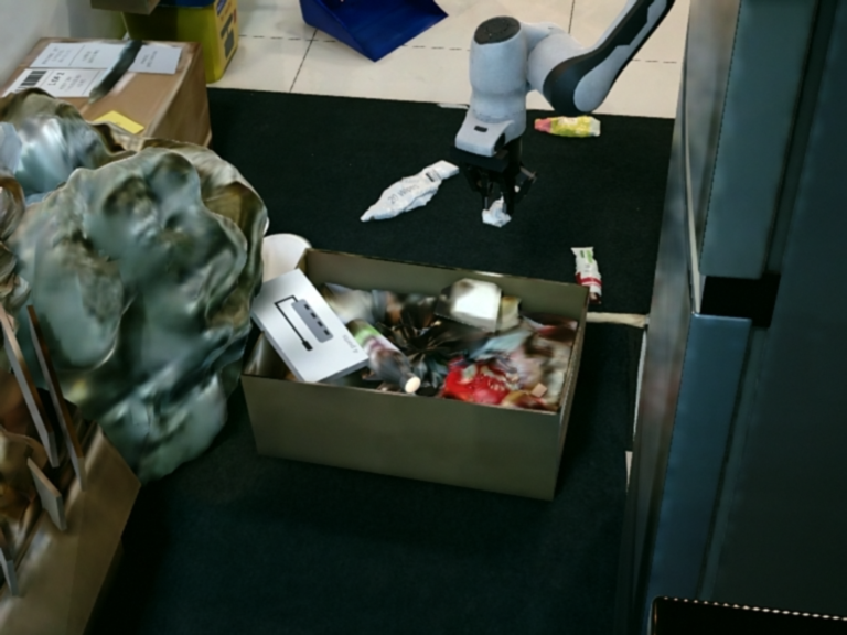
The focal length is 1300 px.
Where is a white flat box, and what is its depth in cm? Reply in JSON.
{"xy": [318, 358], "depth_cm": 200.4}
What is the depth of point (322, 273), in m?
2.22
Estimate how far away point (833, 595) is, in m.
1.23
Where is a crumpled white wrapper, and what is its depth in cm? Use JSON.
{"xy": [406, 200], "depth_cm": 256.6}
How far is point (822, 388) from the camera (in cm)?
105.4
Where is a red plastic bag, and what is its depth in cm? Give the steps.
Pixel: (474, 384)
Opposite edges: (448, 374), (520, 382)
Apparent size = √((520 - 448)² + (382 - 374)²) = 72 px
True size ≈ 11.3 cm
Depth = focal length × true size / apparent size = 1300 × 11.3 / 72 = 204.0 cm
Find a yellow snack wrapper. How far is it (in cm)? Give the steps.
Pixel: (591, 128)
Opposite edges: (535, 126), (599, 126)
Apparent size = 599 - 535 = 64 px
True size ≈ 13.6 cm
Depth = focal length × true size / apparent size = 1300 × 13.6 / 64 = 276.2 cm
